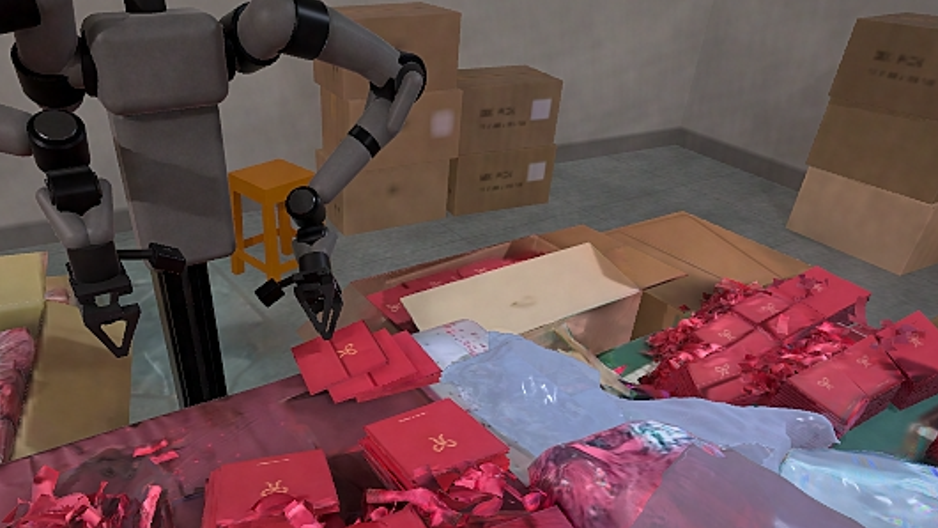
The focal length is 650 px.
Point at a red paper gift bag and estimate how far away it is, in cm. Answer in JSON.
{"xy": [347, 349], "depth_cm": 112.3}
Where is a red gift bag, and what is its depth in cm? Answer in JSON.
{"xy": [930, 348], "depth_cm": 146.3}
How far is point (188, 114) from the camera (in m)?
1.05
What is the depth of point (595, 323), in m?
1.52
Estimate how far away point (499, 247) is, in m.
1.76
